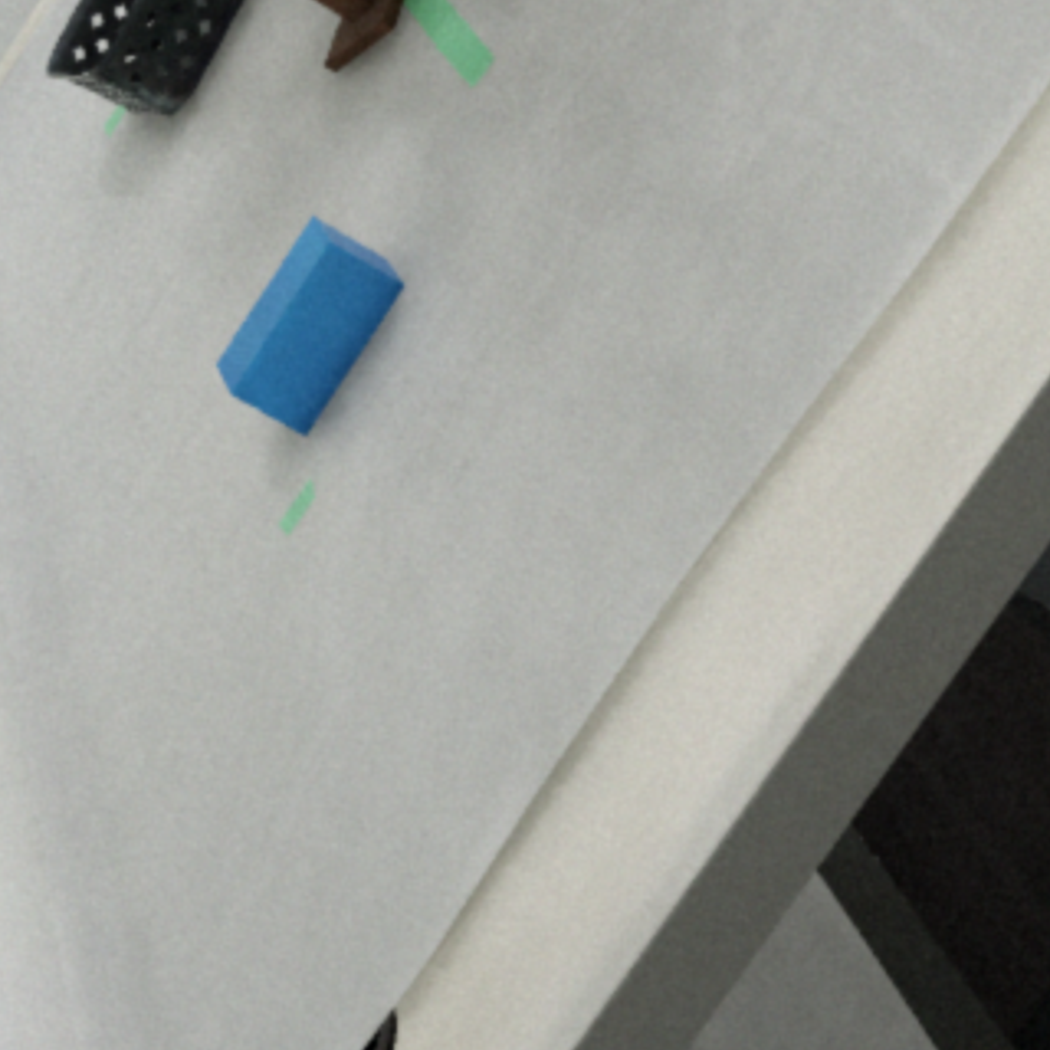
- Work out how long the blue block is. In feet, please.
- 0.3 feet.
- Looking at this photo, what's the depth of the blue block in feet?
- 4.2 feet.
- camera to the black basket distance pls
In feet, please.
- 5.7 feet.
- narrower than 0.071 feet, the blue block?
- No.
